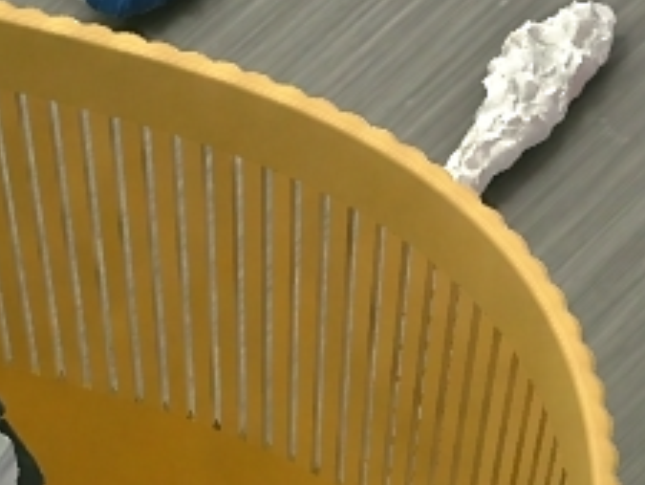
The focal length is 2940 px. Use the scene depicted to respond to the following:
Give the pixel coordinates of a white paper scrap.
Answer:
(534, 55)

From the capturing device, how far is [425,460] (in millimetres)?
507

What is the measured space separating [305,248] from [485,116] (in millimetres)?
332

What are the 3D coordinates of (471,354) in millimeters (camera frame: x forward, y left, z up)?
(473, -24, -18)

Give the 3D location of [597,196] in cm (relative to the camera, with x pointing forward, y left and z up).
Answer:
(81.1, -7.6, 1.3)

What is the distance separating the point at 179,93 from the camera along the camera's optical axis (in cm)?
46.9

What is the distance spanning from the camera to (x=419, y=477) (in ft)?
1.682

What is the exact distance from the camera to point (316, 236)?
48.2cm

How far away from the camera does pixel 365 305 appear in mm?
488

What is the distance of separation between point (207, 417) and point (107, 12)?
316mm

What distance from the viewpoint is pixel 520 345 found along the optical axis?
0.451 metres

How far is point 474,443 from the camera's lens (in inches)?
19.13

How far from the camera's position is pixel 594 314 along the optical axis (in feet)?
2.593
